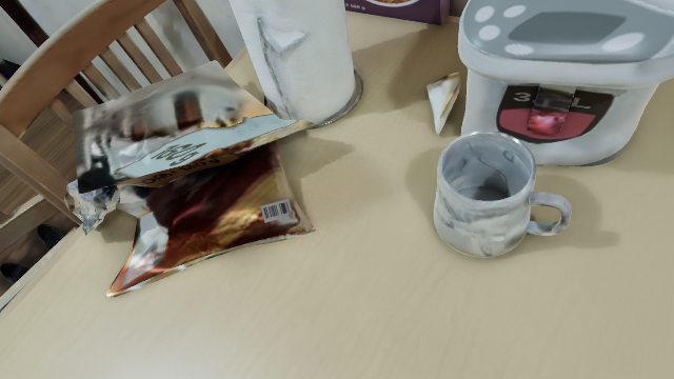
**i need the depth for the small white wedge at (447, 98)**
About 598 millimetres.

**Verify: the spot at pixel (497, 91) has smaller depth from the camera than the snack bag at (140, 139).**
Yep.

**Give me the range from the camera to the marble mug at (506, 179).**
About 522 millimetres.

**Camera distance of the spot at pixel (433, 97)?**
About 635 millimetres.

